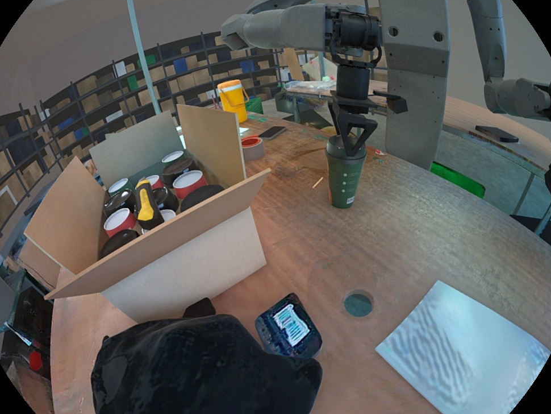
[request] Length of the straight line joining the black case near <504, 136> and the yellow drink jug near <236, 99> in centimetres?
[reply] 150.1 centimeters.
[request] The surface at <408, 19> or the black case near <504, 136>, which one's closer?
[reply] The surface at <408, 19>.
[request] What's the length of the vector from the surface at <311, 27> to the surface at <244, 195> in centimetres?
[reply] 31.6 centimeters.
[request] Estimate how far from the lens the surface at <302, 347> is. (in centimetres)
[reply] 21.4 centimeters.
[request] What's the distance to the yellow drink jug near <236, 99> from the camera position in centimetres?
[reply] 101.5 centimeters.
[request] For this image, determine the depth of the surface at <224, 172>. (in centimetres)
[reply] 32.9 centimeters.
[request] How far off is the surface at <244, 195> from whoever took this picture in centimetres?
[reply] 21.4 centimeters.
